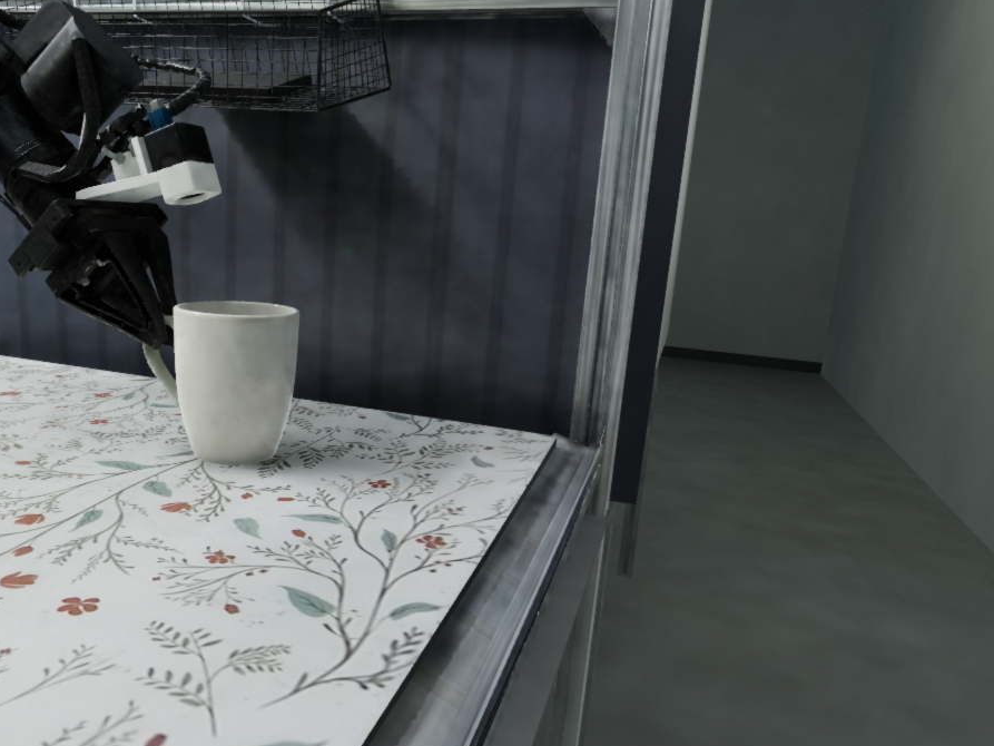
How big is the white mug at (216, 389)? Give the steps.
Actual size ≈ 12.0 cm
Endpoints: (212, 463), (223, 300)
Size in the image = sqrt((223 - 212)^2 + (463 - 300)^2) = 163 px
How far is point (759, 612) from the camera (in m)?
2.042
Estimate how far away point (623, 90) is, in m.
0.632
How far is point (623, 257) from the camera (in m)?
0.657
